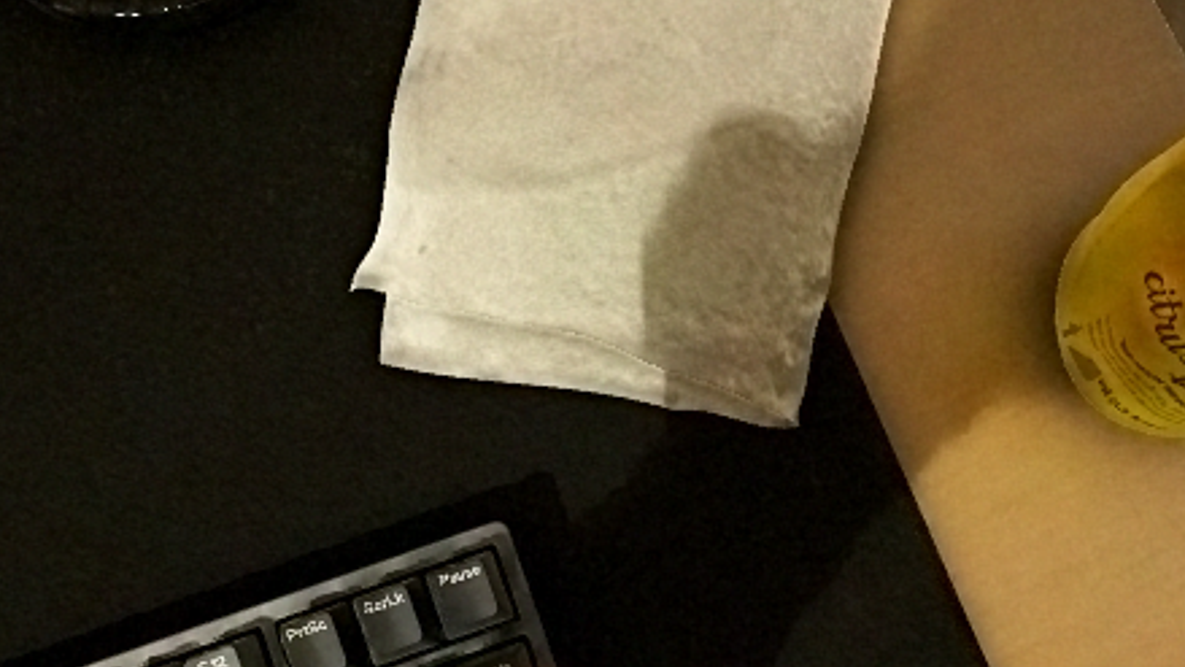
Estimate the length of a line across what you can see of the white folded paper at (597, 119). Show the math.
True size ≈ 13.0 cm
Opposite edges: (402, 75), (849, 176)
Size in pixels = √((849 - 402)² + (176 - 75)²) = 458 px
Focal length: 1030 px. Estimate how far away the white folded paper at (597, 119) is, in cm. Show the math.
Distance from the camera = focal length × true size / size in pixels = 1030 × 13.0 / 458 = 29.2 cm
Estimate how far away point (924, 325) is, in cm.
29.7
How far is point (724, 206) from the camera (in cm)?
29.1
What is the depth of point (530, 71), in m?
0.294
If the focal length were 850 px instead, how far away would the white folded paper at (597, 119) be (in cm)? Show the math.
Distance from the camera = focal length × true size / size in pixels = 850 × 13.0 / 458 = 24.1 cm
